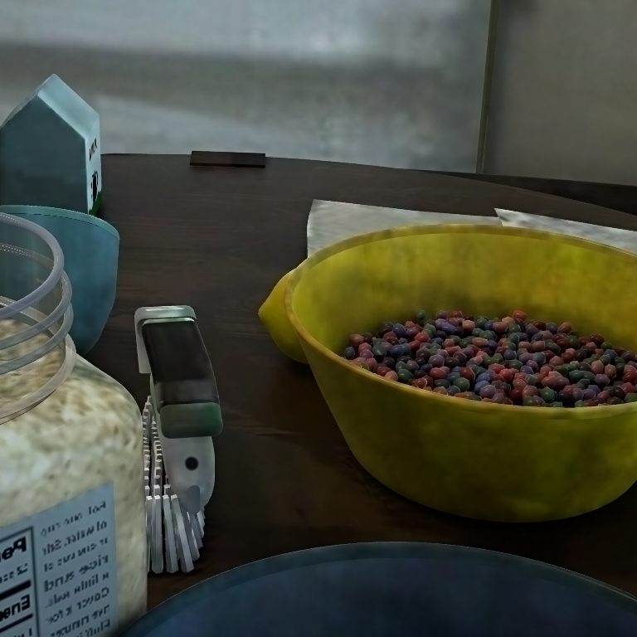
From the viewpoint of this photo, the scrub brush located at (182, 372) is 17.4 in away.
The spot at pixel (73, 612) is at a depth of 11.8 in.
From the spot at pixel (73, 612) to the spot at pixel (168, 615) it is 1.1 in.
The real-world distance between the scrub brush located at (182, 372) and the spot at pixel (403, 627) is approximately 5.3 in.
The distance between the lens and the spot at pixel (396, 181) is 33.0 in.
